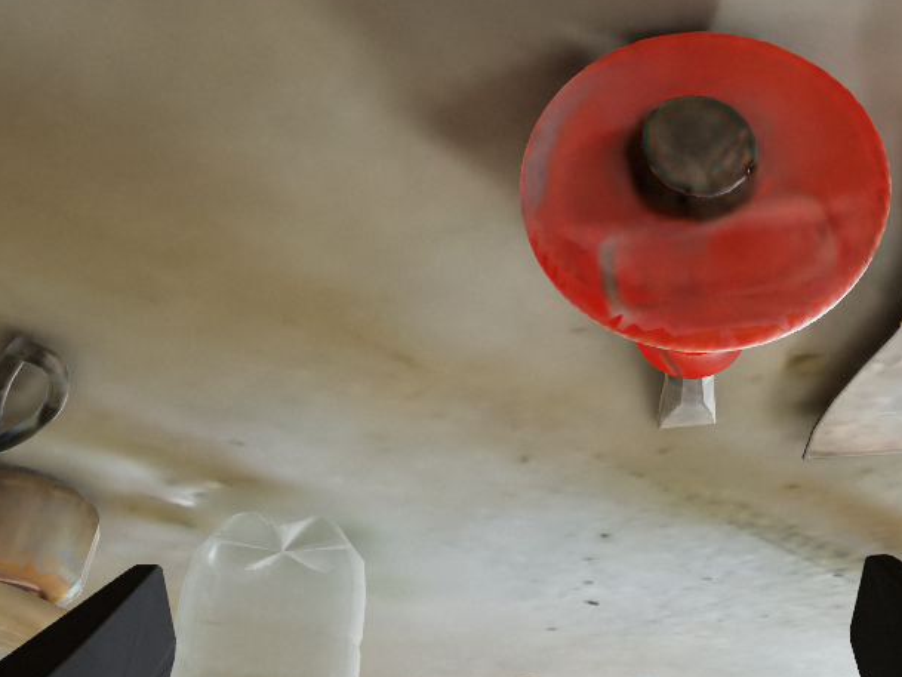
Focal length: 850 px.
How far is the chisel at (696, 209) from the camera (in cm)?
18.5
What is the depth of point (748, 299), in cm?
16.4
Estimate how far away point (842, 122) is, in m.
0.18
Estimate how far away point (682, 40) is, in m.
0.20
